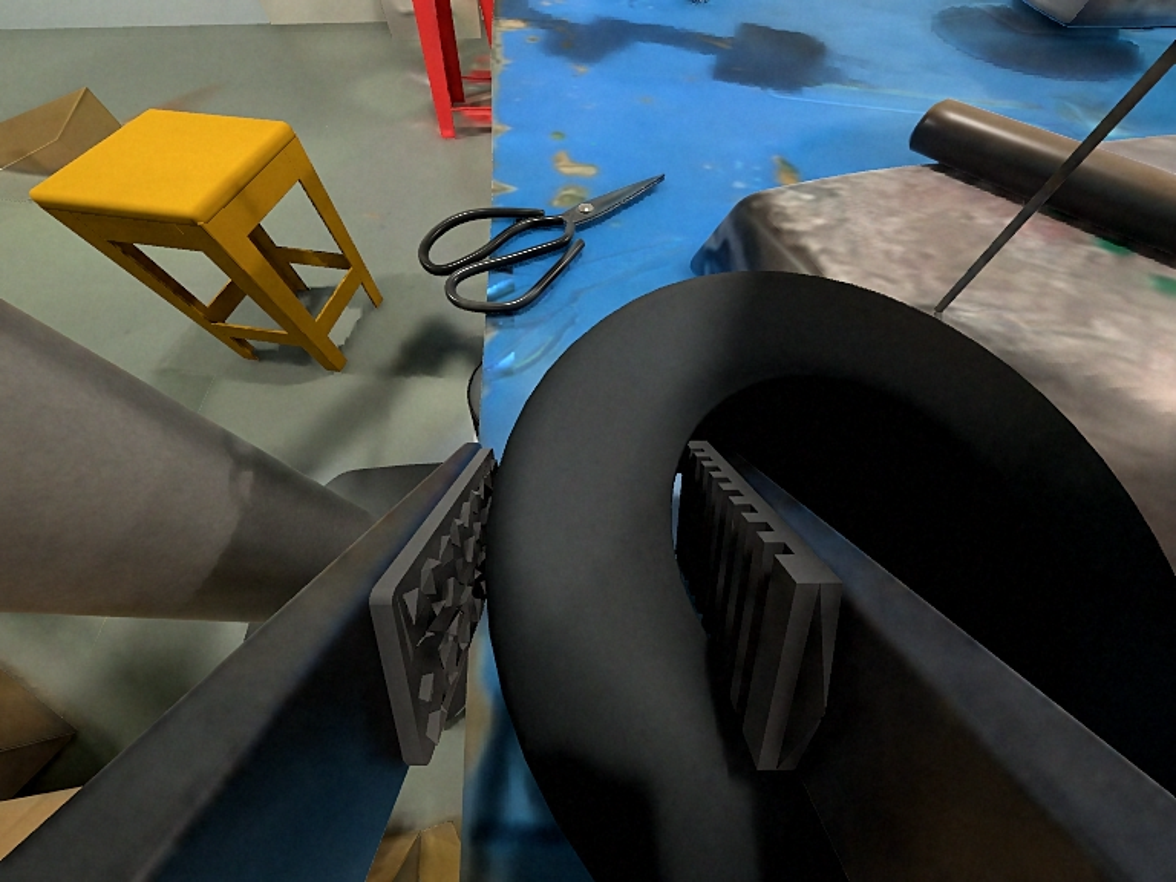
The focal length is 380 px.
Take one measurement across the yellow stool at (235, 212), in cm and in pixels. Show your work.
Actual span ≈ 48.6 cm
Opposite edges: (169, 303), (295, 133)
Apparent span = sqrt((295 - 169)^2 + (303 - 133)^2) = 212 px
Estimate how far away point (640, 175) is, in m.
0.299
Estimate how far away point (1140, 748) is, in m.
0.052
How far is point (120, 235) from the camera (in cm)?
71.5
